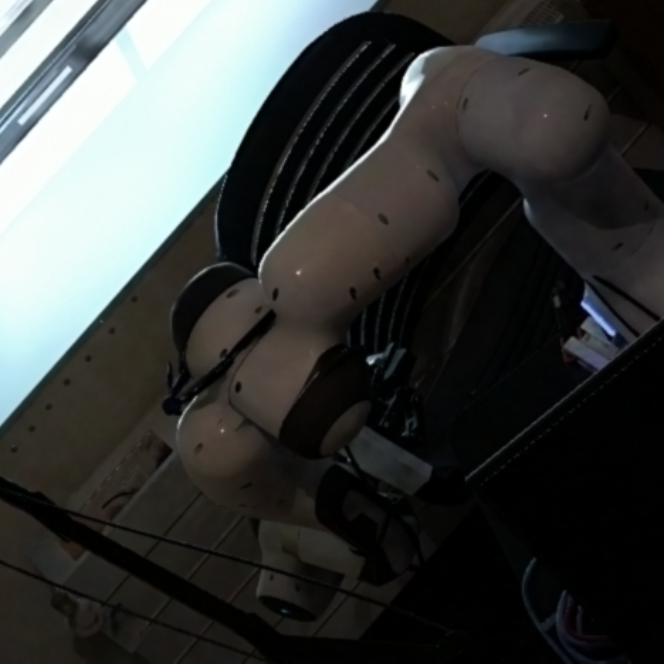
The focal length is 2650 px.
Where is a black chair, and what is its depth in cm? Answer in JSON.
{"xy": [307, 78], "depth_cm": 333.7}
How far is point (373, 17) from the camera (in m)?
3.338
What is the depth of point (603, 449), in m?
2.312
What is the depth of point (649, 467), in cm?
232.0
